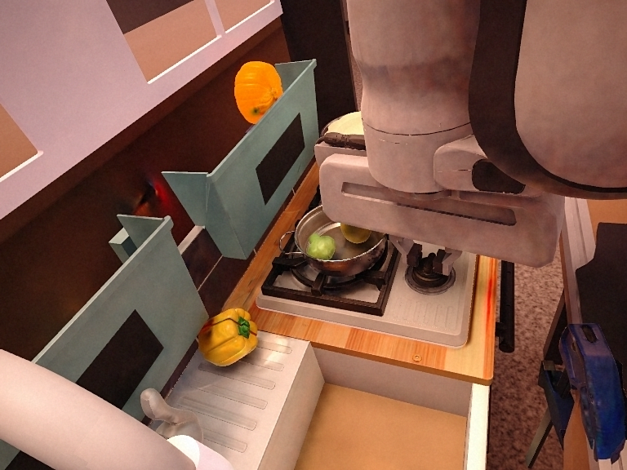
the depth at the black bar at pixel [509, 313]?
1) 407 mm 2) 225 mm
1) 407 mm
Determine whether the surface at [432, 210] is positioned farther from the camera than the surface at [412, 68].
1) Yes 2) No
1) Yes
Depth to the surface at [135, 168], please.
1) 733 mm 2) 474 mm
2) 474 mm
The surface at [51, 205] and the yellow bell pepper at pixel [237, 313]: distance?
1) 223 mm 2) 455 mm 3) 54 mm 4) 110 mm
1) 223 mm
Report the depth value at the yellow bell pepper at pixel [237, 313].
1) 361 mm 2) 731 mm 3) 1483 mm
1) 361 mm
Am I right that the surface at [421, 161] is closer to the camera than the surface at [51, 205], or not?
1) No 2) Yes
2) Yes
Does the surface at [129, 298] lie farther from the camera than the surface at [473, 294]?
1) Yes 2) No
2) No
